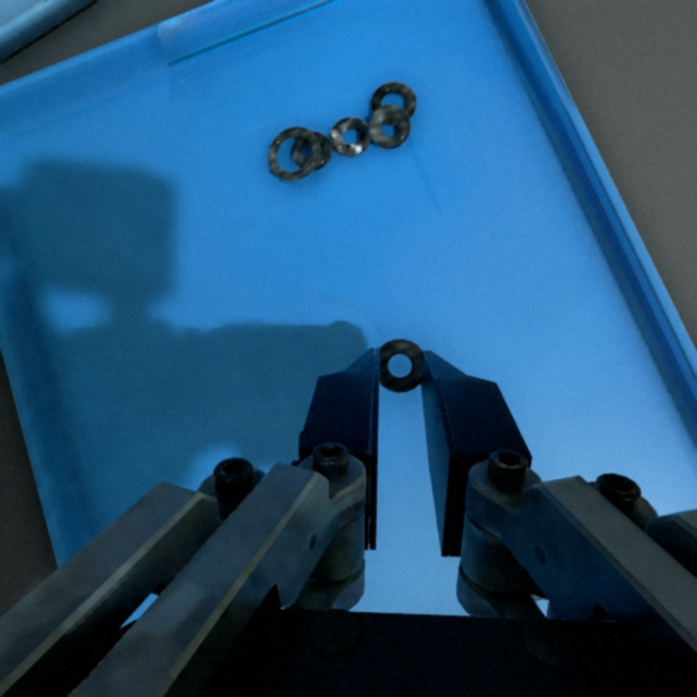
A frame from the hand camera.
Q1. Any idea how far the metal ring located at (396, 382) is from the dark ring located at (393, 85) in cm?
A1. 11.2

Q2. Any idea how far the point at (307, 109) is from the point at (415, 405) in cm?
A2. 11.3

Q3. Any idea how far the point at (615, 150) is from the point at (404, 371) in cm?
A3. 10.9

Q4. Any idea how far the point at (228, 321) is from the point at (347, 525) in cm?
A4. 11.4

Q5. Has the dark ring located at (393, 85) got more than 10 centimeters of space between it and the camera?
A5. Yes

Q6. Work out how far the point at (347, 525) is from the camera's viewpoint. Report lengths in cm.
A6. 6.8

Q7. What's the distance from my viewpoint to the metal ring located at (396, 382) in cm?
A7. 13.1

